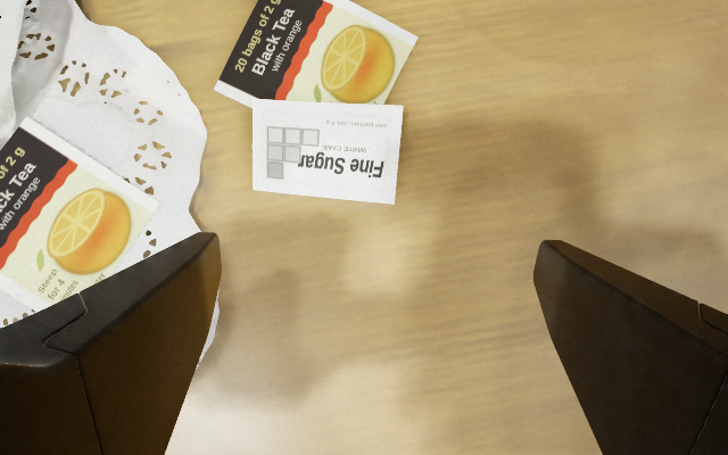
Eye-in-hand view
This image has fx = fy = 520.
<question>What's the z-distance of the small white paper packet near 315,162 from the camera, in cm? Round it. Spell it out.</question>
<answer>Twenty centimetres</answer>
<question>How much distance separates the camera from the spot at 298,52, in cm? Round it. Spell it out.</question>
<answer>Twenty centimetres</answer>
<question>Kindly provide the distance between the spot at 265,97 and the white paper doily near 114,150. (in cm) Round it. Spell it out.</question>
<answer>Six centimetres</answer>
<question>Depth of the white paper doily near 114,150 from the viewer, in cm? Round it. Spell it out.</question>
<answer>Twenty centimetres</answer>
